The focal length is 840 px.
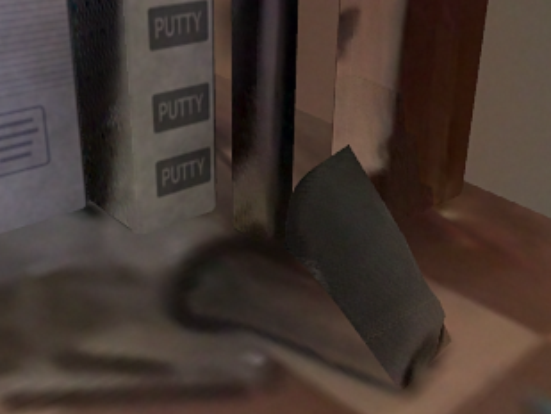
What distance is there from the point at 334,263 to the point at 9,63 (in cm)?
61.9

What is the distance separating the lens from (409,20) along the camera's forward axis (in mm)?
1255

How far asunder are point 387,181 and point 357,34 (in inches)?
10.72

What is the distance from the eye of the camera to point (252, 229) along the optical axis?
1362 mm

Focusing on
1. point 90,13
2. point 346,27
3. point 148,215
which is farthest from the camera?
point 148,215

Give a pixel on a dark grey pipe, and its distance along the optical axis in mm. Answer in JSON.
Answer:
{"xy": [364, 261], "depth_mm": 964}

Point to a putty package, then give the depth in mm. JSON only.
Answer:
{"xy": [154, 16], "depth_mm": 1244}

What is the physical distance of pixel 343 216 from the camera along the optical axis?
95.2 centimetres

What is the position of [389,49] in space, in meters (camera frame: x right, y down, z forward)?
(0.170, -0.235, 1.249)

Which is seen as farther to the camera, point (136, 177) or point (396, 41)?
point (136, 177)

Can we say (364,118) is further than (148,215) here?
No

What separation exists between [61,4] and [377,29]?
473mm

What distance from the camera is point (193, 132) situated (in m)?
1.369

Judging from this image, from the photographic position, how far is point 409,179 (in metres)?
1.405

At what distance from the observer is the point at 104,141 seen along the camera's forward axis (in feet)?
4.495

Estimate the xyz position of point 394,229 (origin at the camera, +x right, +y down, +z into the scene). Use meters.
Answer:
(0.139, 0.026, 0.972)

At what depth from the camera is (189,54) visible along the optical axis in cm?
130.8

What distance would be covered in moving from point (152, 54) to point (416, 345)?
22.81 inches

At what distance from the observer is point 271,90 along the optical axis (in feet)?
4.139

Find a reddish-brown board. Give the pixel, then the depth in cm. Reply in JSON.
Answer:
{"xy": [386, 59], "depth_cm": 125.3}
